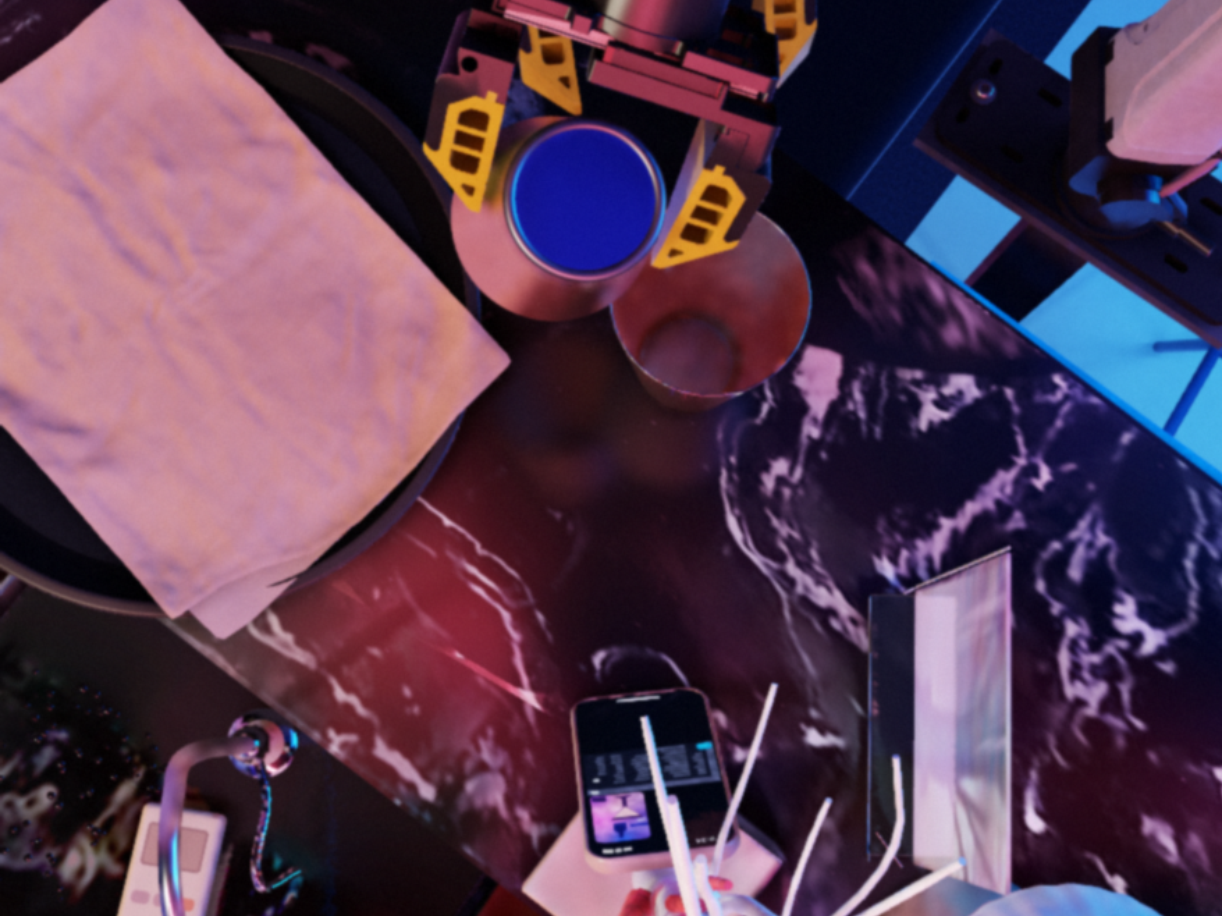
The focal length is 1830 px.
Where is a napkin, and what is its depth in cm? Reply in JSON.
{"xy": [173, 325], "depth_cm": 99.5}
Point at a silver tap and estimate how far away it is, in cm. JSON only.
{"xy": [260, 752], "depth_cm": 100.9}
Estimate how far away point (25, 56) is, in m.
1.017
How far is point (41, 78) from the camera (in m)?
0.995
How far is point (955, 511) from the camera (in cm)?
102.1
